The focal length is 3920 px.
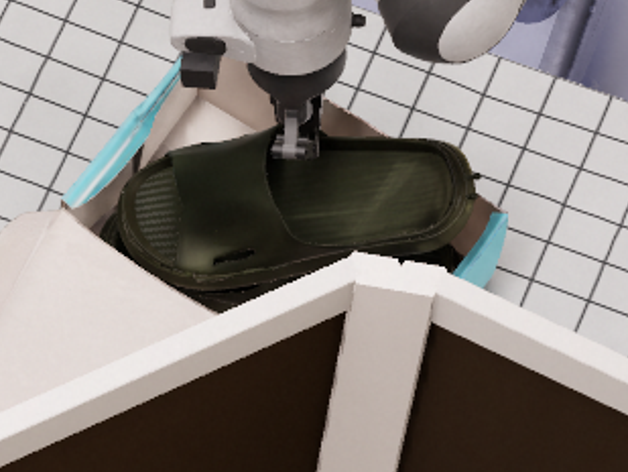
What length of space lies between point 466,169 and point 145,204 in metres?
0.257

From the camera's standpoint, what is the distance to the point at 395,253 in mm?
2964

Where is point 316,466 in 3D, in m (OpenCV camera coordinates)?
(0.001, 0.126, 2.141)

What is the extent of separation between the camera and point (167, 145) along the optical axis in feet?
10.295

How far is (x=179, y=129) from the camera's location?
3147 millimetres

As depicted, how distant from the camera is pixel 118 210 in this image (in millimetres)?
3038

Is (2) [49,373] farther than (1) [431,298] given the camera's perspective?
Yes

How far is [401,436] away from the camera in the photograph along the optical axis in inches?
82.16

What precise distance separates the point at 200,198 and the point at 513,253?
281 mm

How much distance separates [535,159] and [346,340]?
1172mm

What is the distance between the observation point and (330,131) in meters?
3.089

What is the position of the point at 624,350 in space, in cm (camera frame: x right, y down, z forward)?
(24.4, 9.0, 308.0)

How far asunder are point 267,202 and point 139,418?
38.90 inches

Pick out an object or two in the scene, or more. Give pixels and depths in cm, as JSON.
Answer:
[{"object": "dark green slipper", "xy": [379, 210], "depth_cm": 297.4}]

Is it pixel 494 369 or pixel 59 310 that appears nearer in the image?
pixel 494 369

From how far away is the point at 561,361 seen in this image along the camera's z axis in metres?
1.957

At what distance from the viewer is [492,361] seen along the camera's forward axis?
1.997m
